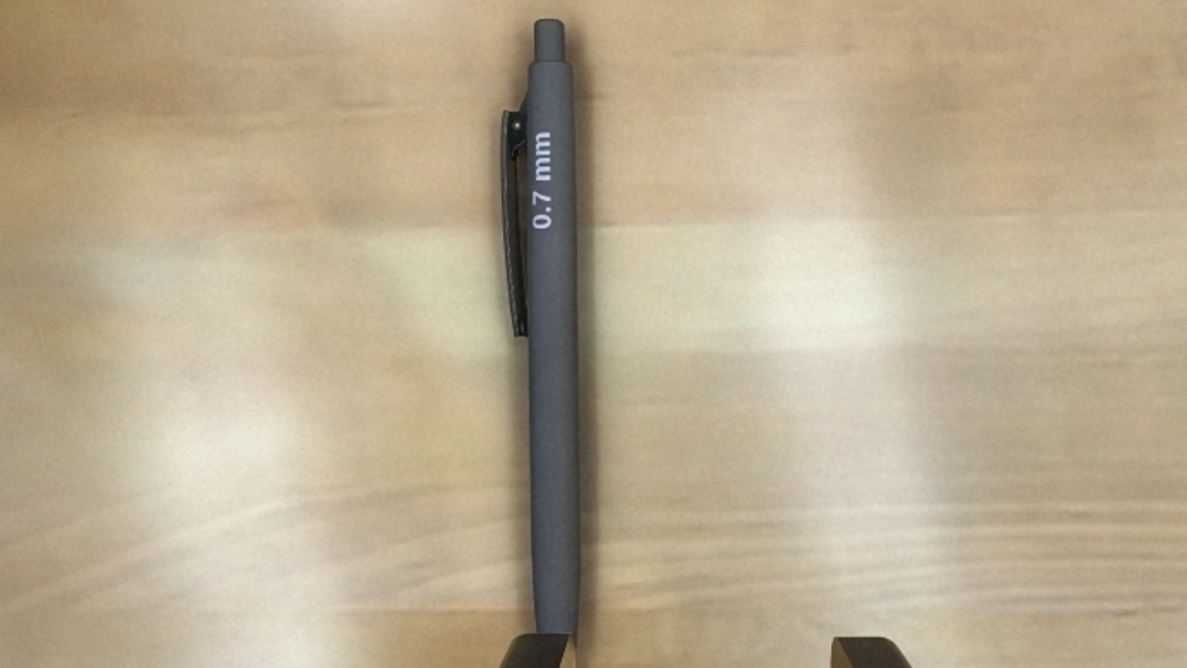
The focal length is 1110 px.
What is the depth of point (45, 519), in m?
0.239
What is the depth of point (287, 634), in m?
0.234
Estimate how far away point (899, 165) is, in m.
0.225
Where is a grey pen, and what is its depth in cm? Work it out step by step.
Location: (559, 301)
Edge pixels: (513, 334), (578, 332)
Size in the image = sqrt((578 - 513)**2 + (334 - 332)**2) = 65 px
Real size ~ 1.3 cm
Distance from the camera = focal length * real size / size in the image = 1110 * 1.3 / 65 = 22.2 cm
